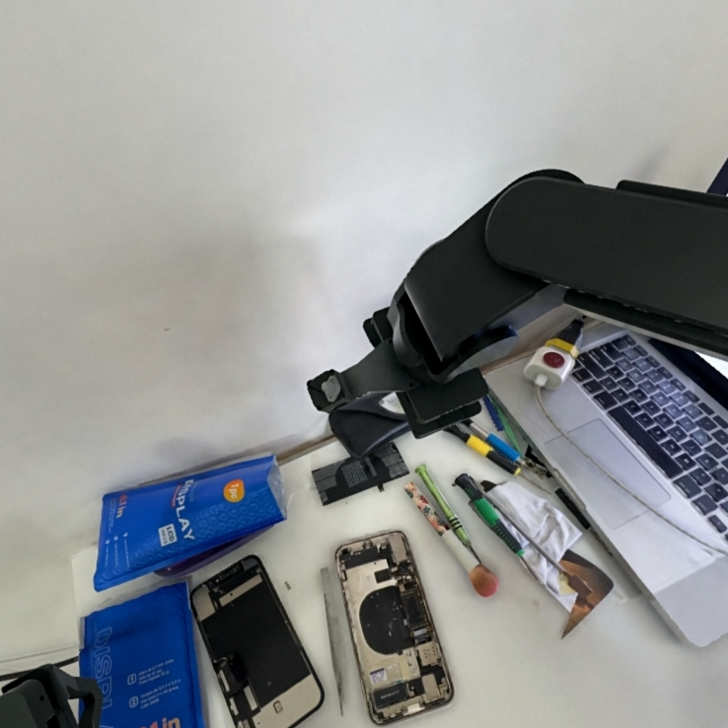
(1) Farther one, the phone display assembly located at [256, 704] or the spot at pixel [630, 284]?
Solution: phone display assembly located at [256, 704]
(2) Which is closest to the camera between the spot at pixel [653, 532] and the phone housing located at [399, 670]?
Solution: phone housing located at [399, 670]
(3) Can you tell how far the blue screen package located at [138, 523] is from the camera in inches? Digits only.
Solution: 13.6
(4) From the camera, how far is the black phone battery located at [329, 490] in inches? Digits only.
Solution: 16.8
(5) camera to the spot at pixel [605, 376] distance pls
(in inches) Digits only.
Solution: 19.4
(6) Depth estimate for the black phone logic board located at [411, 591], please. (in inches) Digits only.
Solution: 14.0
(7) Which of the spot at pixel [484, 519] or the spot at pixel [552, 289] is the shorter distance from the camera?
Solution: spot at pixel [552, 289]
